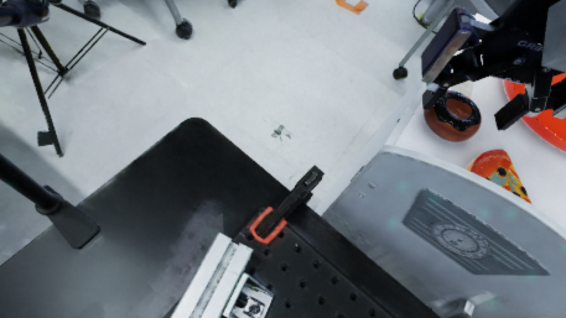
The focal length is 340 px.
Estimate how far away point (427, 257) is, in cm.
43.2
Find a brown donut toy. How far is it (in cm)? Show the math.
Location: (465, 116)
Opposite edges: (435, 134), (474, 101)
Apparent size = √((474 - 435)² + (134 - 101)²) = 51 px
Actual size ≈ 5.8 cm
Distance = focal length × actual size / apparent size = 340 × 5.8 / 51 = 38.7 cm
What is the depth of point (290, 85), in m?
1.417
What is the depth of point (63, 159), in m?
1.108
